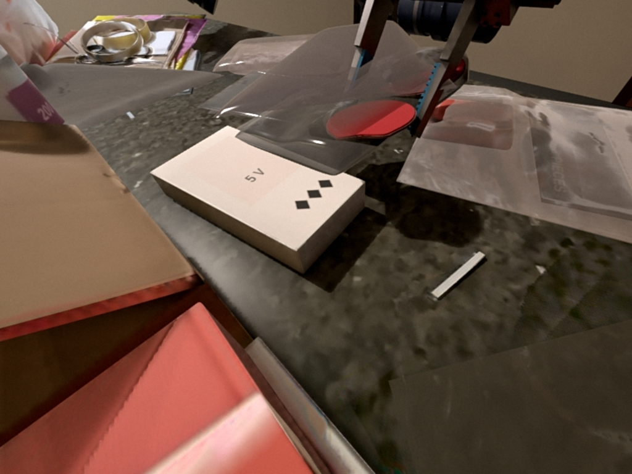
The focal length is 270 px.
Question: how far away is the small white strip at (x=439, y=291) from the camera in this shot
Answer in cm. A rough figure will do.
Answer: 18 centimeters

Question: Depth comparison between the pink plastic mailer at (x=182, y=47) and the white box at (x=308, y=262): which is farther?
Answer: The pink plastic mailer

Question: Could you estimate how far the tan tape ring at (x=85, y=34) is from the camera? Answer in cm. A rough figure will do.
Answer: 46 centimeters

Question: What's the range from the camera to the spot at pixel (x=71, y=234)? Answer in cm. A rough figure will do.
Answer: 9 centimeters

